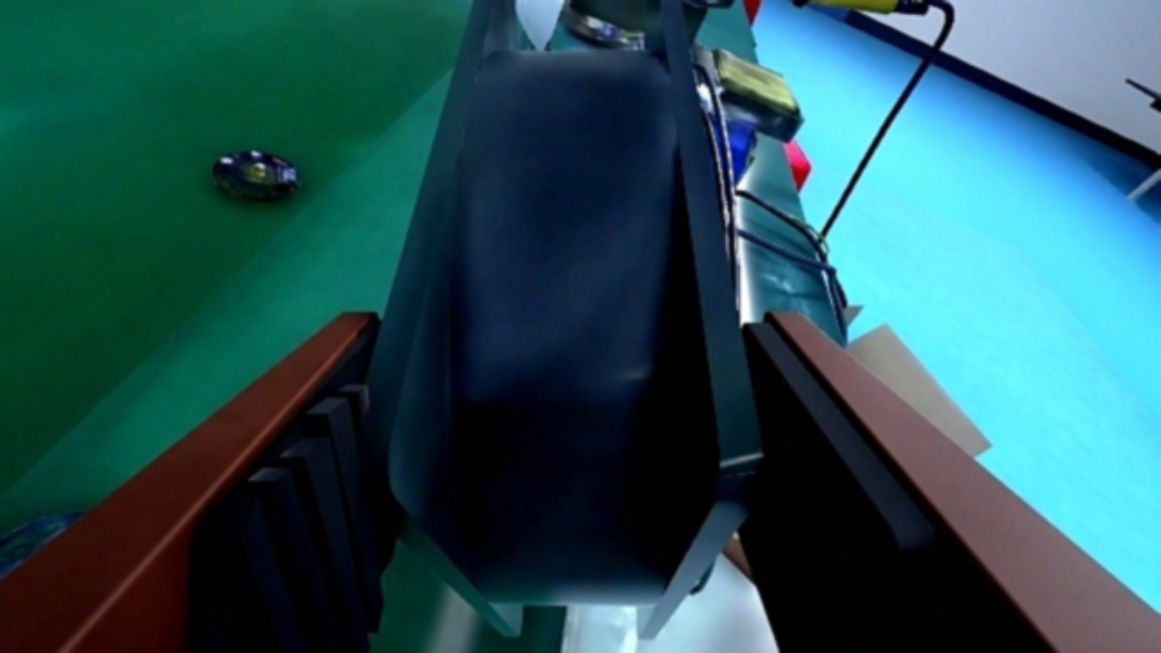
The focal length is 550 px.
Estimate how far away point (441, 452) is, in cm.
7.0
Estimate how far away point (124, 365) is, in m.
0.203
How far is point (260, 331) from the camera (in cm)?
23.2
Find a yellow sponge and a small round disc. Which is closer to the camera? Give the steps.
Yellow sponge: pixel (775, 95), depth ≈ 35.0 cm
Small round disc: pixel (260, 178), depth ≈ 28.7 cm
Compare the depths: 28.7 < 35.0
Answer: small round disc
